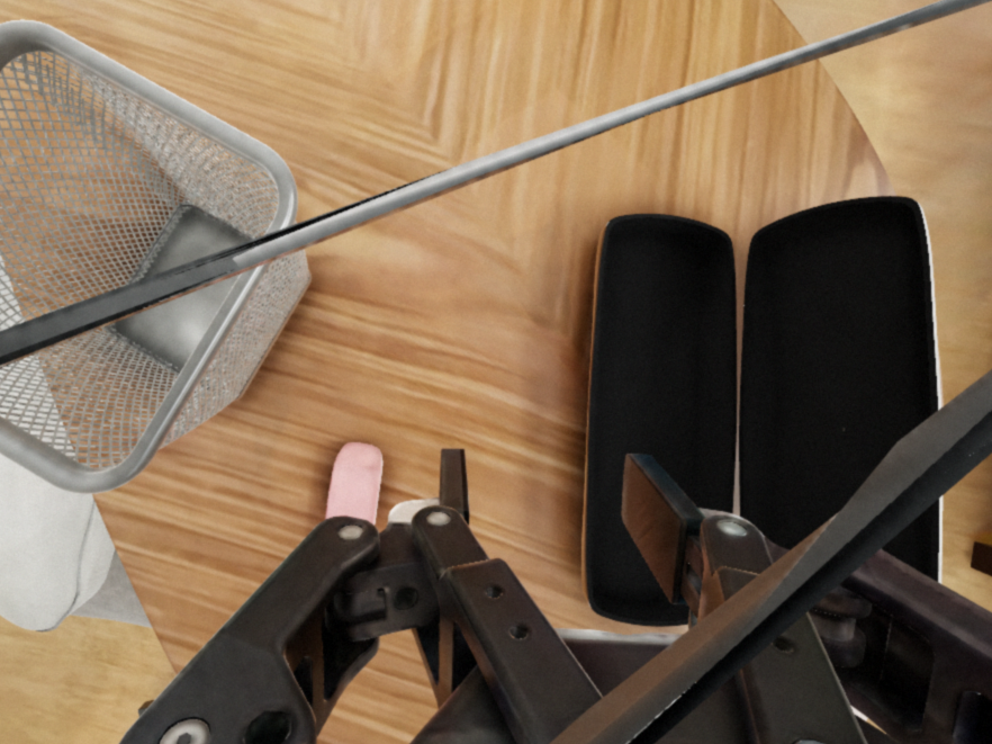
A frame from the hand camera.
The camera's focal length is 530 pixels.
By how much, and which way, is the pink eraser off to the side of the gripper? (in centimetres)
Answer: Left 7.0cm
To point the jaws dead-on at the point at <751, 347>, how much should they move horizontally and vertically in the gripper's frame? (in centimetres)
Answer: Right 10.0cm, up 2.5cm
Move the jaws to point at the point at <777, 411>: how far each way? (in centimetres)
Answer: Right 10.7cm, up 0.1cm
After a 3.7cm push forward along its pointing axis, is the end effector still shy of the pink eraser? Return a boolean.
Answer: True
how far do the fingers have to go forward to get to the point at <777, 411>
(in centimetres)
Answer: Roughly 6.1cm
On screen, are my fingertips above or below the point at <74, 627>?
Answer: Above
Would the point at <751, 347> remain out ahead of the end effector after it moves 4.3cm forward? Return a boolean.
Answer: True
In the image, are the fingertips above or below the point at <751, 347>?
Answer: Below
